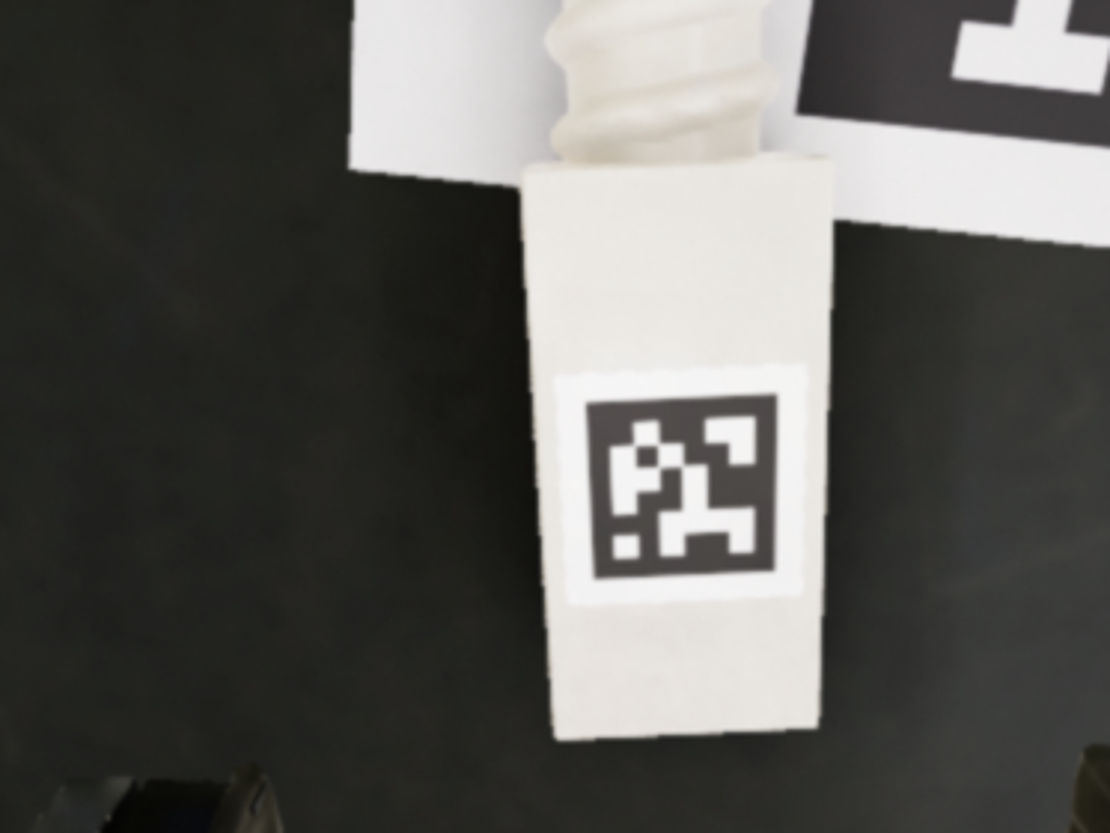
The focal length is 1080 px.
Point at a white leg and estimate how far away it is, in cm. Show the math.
Location: (671, 611)
Edge pixels: (529, 325), (830, 325)
Size in pixels = 830 − 529 = 301 px
Actual size ≈ 3.0 cm
Depth = focal length × actual size / size in pixels = 1080 × 3.0 / 301 = 10.8 cm
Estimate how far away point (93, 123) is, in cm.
12.8
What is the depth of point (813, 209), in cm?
10.4
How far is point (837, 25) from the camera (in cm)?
12.6
